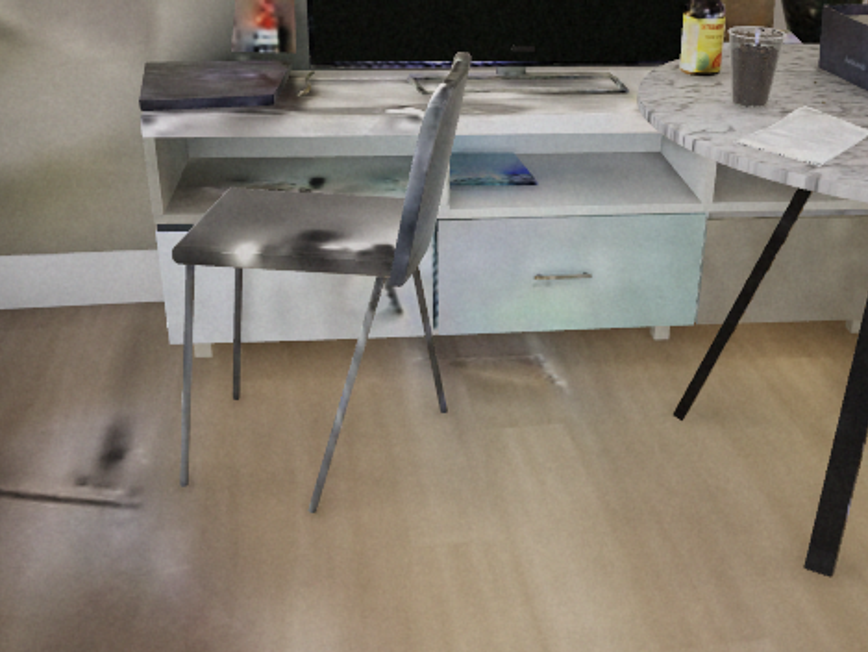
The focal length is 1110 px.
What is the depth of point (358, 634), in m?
1.774
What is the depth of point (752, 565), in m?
1.965
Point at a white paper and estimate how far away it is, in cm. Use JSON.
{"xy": [791, 136], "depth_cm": 173.4}
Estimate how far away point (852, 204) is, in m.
2.526
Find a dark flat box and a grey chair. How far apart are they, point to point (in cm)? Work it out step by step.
Dark flat box: pixel (252, 78), depth ~ 241.9 cm
Grey chair: pixel (345, 226), depth ~ 203.4 cm
Difference across the image ~ 44.7 cm
Depth difference = 241.9 - 203.4 = 38.5 cm
Total distance = sqrt(difference across the image**2 + depth difference**2) = sqrt(44.7**2 + 38.5**2) = 59.0 cm
